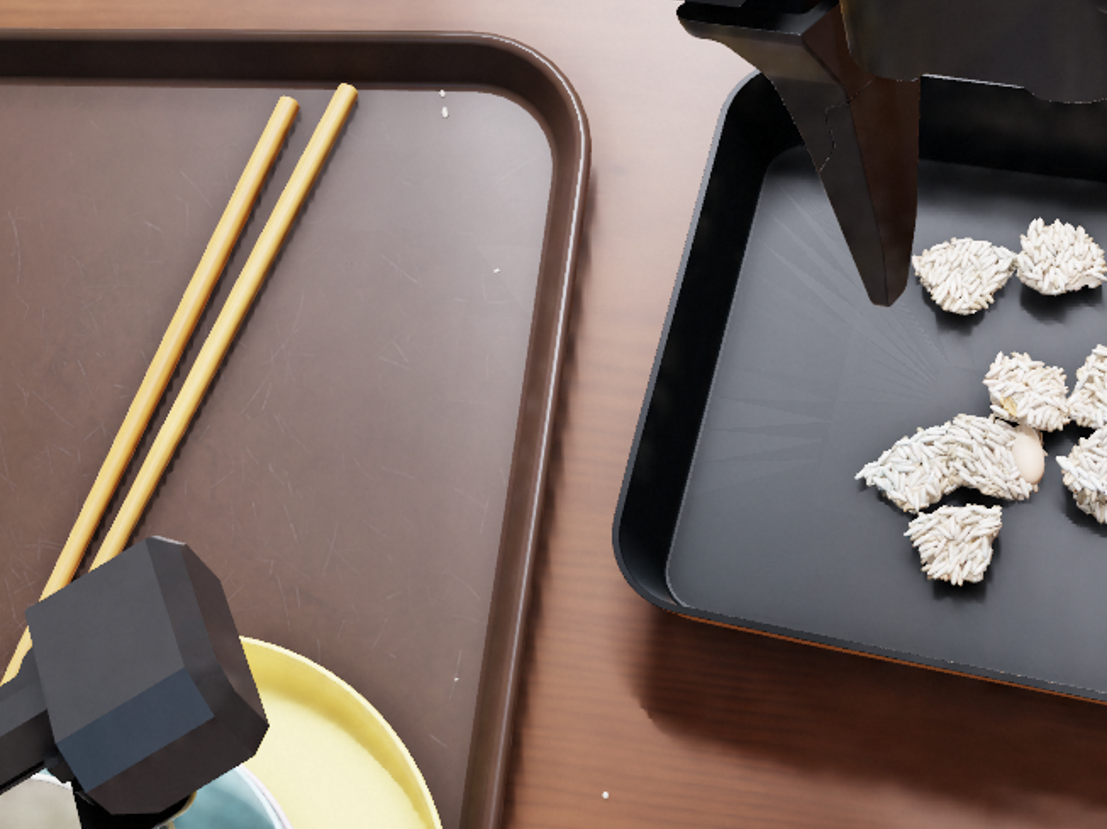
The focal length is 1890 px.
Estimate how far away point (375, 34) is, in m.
0.660
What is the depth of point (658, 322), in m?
0.629
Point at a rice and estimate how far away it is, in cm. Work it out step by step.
Position in the image: (1026, 394)
Edges: (985, 376), (1065, 403)
Apparent span = sqrt((1065 - 985)^2 + (403 - 376)^2) = 84 px
Actual span: about 2.6 cm
Depth = focal length * actual span / apparent span = 1890 * 2.6 / 84 = 58.5 cm
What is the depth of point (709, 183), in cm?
59.3
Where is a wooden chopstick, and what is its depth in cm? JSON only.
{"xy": [282, 216], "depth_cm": 65.4}
